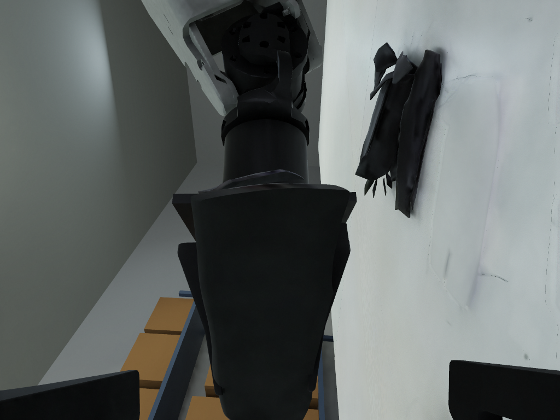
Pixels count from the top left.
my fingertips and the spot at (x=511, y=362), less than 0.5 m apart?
yes
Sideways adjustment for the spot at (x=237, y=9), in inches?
left: 1.6 in
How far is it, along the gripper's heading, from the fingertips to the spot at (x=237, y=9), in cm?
~22.5 cm
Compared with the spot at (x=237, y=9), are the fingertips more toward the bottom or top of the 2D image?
bottom
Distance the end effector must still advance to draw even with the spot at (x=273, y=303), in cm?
~4.9 cm
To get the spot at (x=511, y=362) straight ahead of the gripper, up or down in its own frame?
down
